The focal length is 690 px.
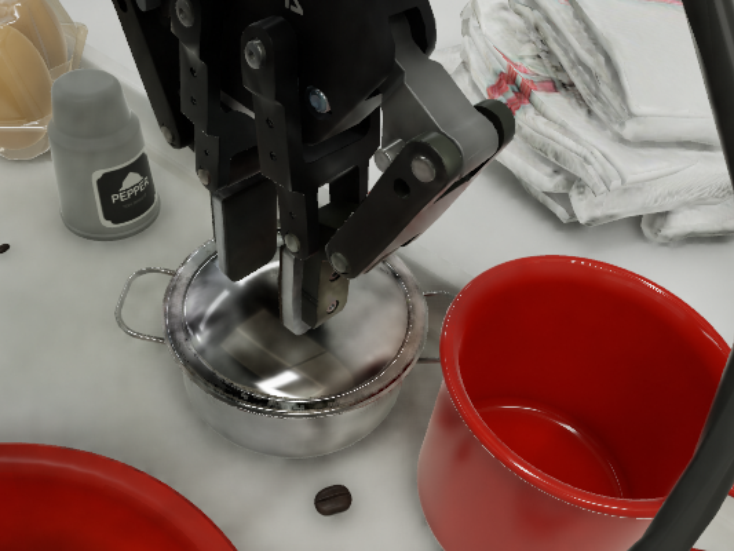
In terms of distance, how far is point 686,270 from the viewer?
0.363m

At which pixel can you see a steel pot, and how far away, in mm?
(307, 441), 245 mm

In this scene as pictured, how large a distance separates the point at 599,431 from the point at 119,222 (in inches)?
8.99

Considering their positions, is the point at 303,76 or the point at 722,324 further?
the point at 722,324

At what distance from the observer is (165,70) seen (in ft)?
0.687

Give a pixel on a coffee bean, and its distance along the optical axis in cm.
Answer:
[332, 496], 24.3 cm

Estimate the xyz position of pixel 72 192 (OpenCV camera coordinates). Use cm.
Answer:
(-13.2, -3.7, 31.0)

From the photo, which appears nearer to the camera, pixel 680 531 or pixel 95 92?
pixel 680 531

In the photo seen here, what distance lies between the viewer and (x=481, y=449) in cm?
19.1

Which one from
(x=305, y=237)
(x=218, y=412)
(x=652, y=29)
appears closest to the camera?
(x=305, y=237)

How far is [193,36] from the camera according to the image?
0.171 metres

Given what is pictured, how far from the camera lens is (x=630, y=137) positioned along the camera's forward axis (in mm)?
335

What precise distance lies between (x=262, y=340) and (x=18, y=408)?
102 mm

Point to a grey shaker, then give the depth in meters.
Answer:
(126,204), 0.318 meters

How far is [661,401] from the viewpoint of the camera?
0.235 m

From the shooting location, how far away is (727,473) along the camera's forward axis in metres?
0.078

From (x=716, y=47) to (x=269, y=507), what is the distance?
212mm

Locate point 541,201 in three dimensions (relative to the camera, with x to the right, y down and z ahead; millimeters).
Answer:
(95, -40, 379)

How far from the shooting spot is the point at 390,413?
277mm

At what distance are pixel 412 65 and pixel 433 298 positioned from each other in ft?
0.532
